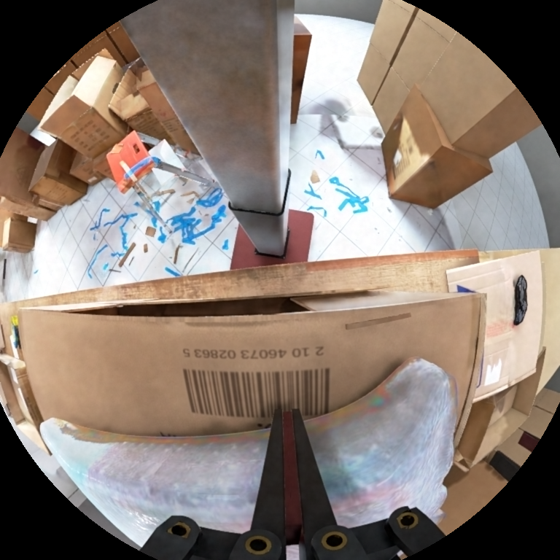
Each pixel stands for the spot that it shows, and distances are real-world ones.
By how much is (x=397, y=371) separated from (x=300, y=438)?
0.240 ft

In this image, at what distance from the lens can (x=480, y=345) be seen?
4.87 inches

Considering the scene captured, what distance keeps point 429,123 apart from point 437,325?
1.217 metres

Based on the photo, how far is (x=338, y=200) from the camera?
52.39 inches

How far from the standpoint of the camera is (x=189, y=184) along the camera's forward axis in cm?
134.6

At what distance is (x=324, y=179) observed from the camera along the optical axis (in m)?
1.337

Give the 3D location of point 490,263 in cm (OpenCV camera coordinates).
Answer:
(56.3, -4.4, 36.0)

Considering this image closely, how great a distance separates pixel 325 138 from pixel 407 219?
0.876 m

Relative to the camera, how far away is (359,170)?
133.8 cm

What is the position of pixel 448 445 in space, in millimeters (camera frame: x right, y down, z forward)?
(99, 97, 67)

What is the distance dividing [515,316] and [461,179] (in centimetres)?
99.4

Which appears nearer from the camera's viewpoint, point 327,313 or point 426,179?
point 327,313

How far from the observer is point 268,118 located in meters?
0.199

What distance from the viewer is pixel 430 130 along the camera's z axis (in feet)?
2.265

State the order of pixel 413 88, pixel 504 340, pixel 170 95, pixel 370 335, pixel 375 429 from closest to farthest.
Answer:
pixel 375 429
pixel 370 335
pixel 170 95
pixel 504 340
pixel 413 88

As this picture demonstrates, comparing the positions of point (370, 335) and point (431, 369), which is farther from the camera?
point (370, 335)

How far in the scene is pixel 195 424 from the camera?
122 millimetres
